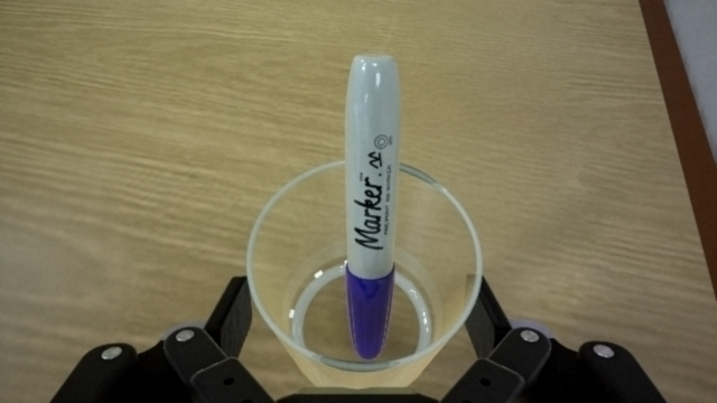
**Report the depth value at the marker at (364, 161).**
15.1 centimeters

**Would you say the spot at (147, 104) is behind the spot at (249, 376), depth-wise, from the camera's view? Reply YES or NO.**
YES

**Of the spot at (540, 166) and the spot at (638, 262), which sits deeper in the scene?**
the spot at (540, 166)

